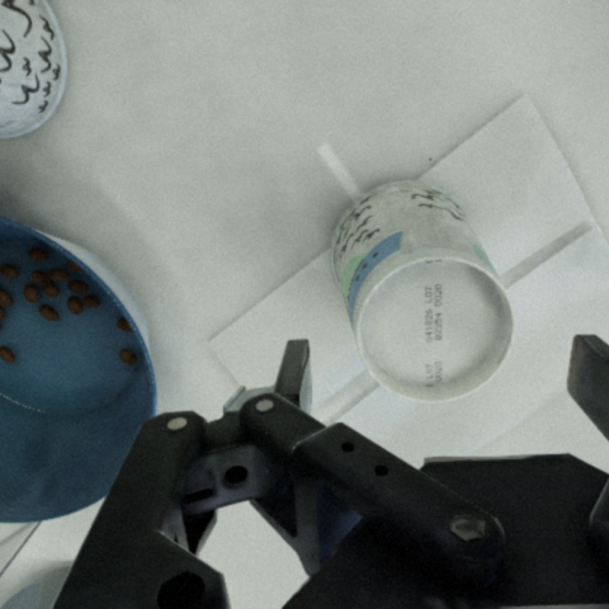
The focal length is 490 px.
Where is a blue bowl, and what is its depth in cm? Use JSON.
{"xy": [60, 458], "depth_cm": 29.3}
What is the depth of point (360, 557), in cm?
7.6
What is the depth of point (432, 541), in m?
0.07
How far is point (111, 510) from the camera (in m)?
0.08
